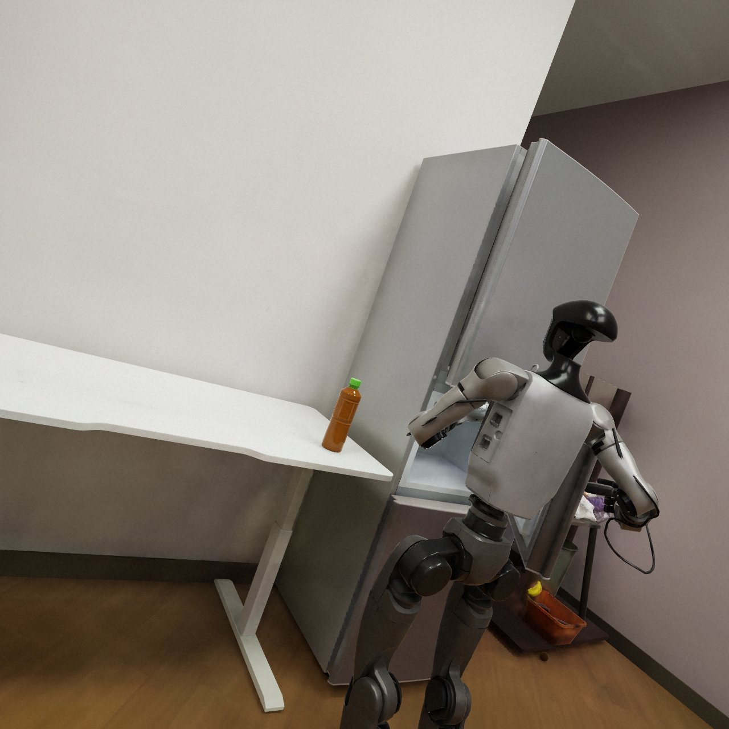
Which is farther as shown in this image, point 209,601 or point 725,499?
point 725,499

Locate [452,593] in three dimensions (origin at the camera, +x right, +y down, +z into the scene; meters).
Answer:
(0.211, 0.550, 1.280)

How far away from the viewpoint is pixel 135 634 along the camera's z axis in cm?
159.5

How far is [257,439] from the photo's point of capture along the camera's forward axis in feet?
4.449

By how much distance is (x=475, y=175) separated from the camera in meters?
1.648

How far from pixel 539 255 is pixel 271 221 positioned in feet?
2.788

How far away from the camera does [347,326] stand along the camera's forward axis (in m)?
1.981

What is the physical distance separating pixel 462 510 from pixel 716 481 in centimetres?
153.1

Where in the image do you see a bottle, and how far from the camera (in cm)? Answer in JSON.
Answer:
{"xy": [334, 441], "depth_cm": 148.2}

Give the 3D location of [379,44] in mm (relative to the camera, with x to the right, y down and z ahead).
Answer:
(48, -1061, 1765)

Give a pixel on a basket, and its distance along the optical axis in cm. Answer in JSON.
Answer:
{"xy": [555, 620], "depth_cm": 232.0}

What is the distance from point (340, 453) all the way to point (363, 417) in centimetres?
33.7

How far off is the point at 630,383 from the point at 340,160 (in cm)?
207.5

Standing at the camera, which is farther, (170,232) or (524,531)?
(170,232)

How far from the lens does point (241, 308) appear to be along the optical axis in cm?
177.5

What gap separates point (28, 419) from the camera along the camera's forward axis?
1.009 metres

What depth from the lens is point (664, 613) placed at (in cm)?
251.5

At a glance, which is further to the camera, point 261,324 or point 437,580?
point 261,324

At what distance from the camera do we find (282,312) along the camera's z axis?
184.8 cm
